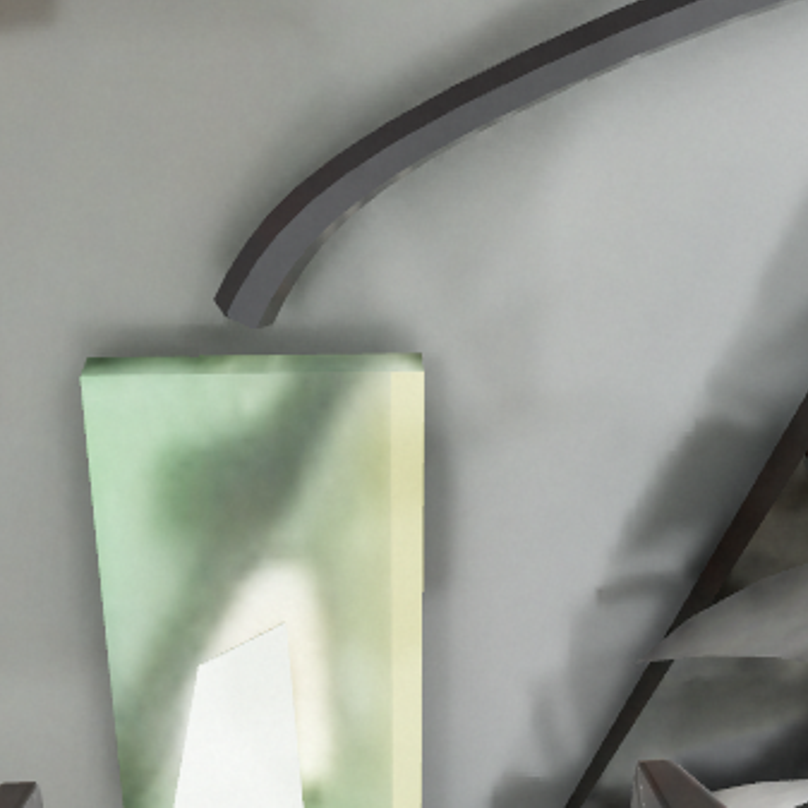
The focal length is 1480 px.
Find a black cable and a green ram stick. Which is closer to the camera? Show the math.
Black cable: at (684, 20), depth ≈ 11.5 cm
Green ram stick: at (315, 629), depth ≈ 14.2 cm
Compare the depths: 11.5 < 14.2
Answer: black cable
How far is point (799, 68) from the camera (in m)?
0.128
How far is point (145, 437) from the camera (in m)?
0.132
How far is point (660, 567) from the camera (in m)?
0.148
